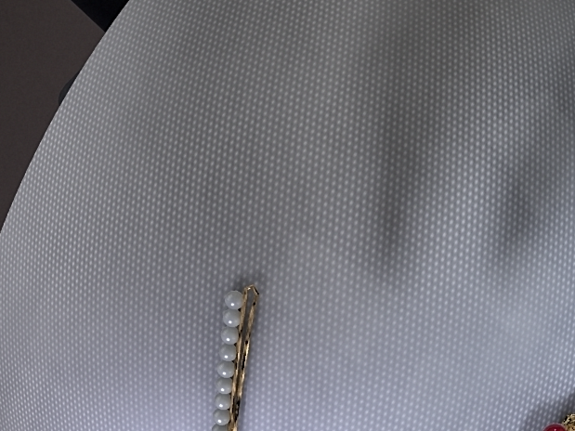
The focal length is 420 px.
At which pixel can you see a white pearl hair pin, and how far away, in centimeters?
(233, 316), 12.3 centimeters

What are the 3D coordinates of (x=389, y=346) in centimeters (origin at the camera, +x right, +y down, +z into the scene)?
(3.1, 4.0, 12.1)

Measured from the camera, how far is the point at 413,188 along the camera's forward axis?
4.91 inches

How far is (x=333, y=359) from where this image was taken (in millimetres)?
123

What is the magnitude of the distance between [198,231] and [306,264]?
0.036 metres

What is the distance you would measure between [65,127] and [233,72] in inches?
2.66

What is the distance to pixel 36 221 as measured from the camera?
142 millimetres

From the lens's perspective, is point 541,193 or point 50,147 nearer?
point 541,193

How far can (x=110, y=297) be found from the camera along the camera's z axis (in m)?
0.135

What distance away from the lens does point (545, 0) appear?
124 millimetres

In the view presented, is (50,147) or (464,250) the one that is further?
(50,147)

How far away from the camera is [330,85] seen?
131 mm

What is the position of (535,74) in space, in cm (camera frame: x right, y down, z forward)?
(8.3, -5.0, 12.3)

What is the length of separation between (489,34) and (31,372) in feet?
0.687

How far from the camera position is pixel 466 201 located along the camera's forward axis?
12.2cm

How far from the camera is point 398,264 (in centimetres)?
12.3

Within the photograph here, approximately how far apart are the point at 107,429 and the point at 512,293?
14.8cm

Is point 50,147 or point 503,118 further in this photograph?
point 50,147
